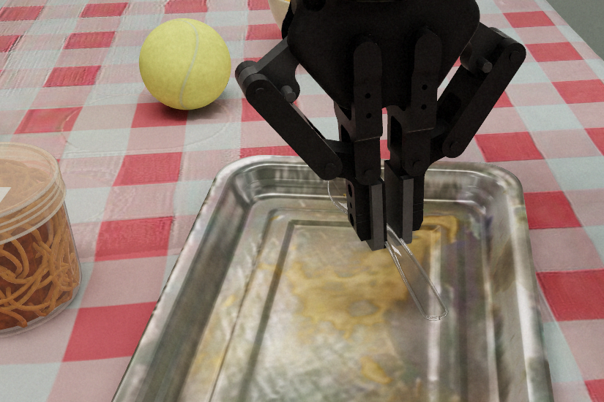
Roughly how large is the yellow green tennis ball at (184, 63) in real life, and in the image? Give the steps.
Physical span ≈ 6.5 cm
Opposite edges: (139, 63), (231, 63)
Apparent span = 231 - 139 = 92 px
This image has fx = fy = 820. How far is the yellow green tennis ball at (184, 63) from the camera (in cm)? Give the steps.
Depth = focal length · physical span / apparent span = 820 · 6.5 / 92 = 57.9 cm
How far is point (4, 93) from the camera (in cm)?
64.7
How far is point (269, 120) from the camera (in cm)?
33.8
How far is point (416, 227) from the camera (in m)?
0.39
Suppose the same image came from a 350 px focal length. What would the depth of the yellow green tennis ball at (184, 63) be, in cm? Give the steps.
Depth = focal length · physical span / apparent span = 350 · 6.5 / 92 = 24.7 cm
